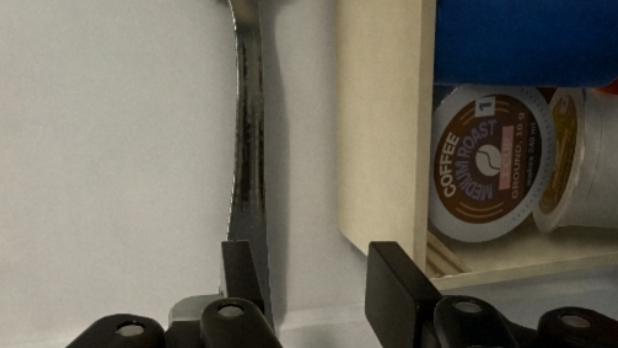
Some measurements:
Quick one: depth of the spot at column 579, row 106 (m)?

roughly 0.207 meters

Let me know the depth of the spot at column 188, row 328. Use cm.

roughly 12.6 centimeters

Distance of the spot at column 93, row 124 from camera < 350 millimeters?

yes

